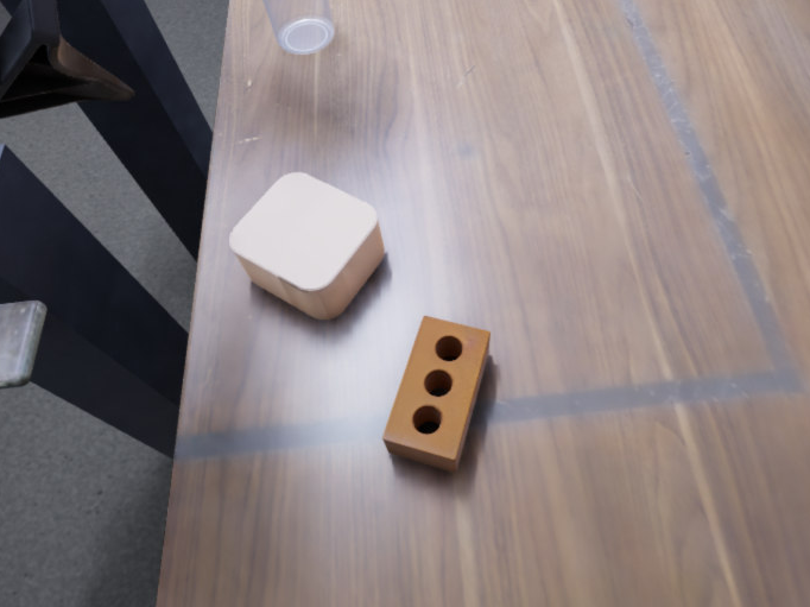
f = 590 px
The true width of the pale box near (311, 269) is 11.5 cm.
The true width of the orange brown block near (441, 409) is 5.6 cm.
Judging from the image, the orange brown block near (441, 409) is about 10.6 cm long.
Seen from the camera, the orange brown block near (441, 409) lies at a depth of 42.1 cm.
Going straight from the orange brown block near (441, 409) to the pale box near (311, 269) covers 15.2 cm.
